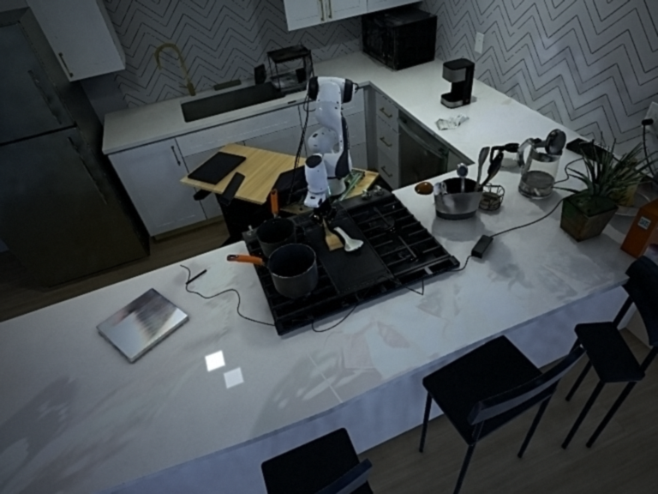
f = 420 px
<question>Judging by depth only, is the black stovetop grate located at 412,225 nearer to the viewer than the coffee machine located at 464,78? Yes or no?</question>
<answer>yes</answer>
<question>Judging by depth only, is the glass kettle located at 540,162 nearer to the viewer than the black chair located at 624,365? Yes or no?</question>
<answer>no</answer>
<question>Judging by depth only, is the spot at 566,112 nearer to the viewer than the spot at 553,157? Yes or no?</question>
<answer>no</answer>
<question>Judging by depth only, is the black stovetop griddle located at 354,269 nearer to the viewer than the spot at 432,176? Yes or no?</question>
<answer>yes</answer>
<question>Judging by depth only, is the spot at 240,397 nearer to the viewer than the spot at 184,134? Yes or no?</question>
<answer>yes</answer>
